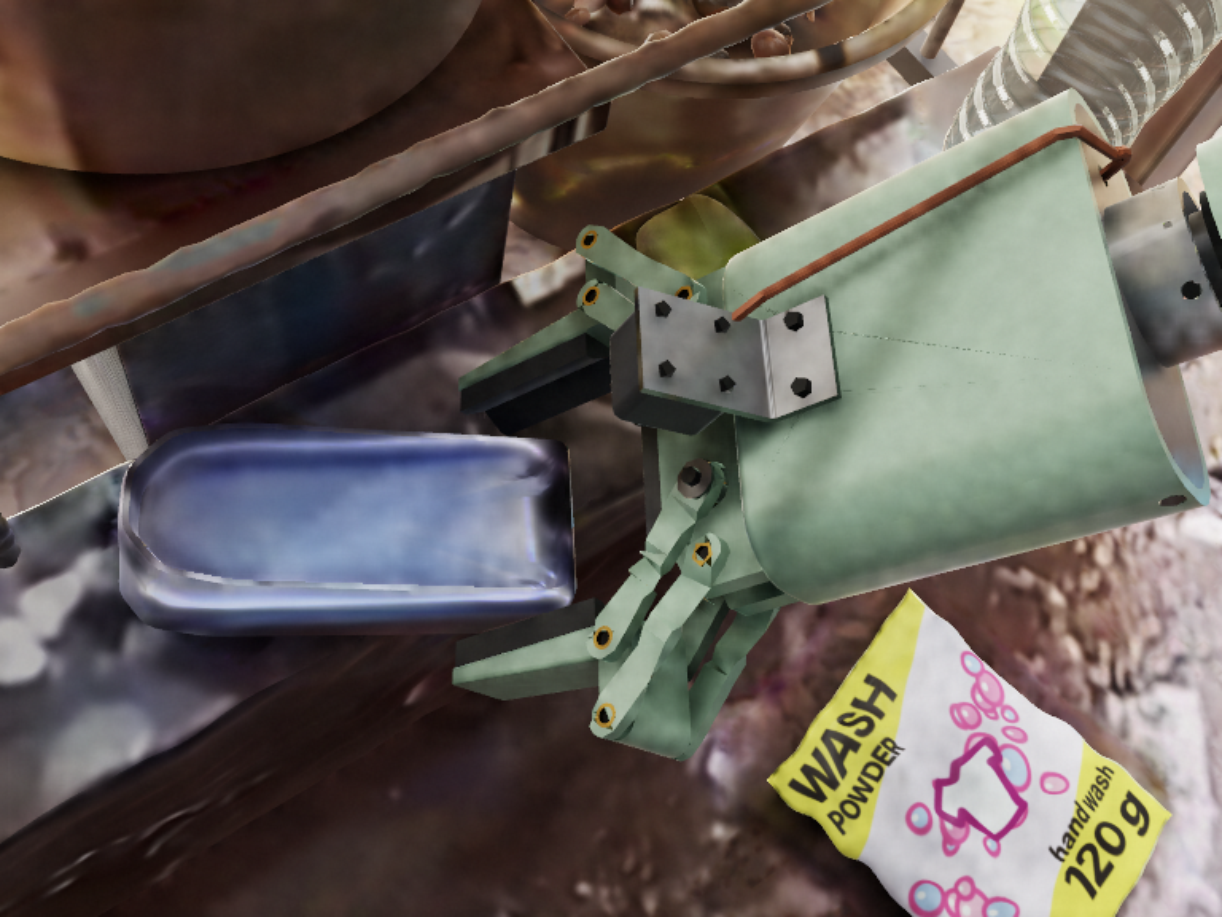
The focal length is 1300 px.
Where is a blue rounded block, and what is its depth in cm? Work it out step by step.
Pixel: (468, 553)
Edge pixels: (117, 530), (574, 530)
Size in the image = 574 − 117 = 457 px
Real size ≈ 12.7 cm
Distance from the camera = focal length × real size / size in the image = 1300 × 12.7 / 457 = 36.1 cm
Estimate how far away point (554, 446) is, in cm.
39.4
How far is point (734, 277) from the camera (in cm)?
32.9
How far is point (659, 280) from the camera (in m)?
0.351
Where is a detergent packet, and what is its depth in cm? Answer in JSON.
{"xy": [1009, 814], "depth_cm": 48.3}
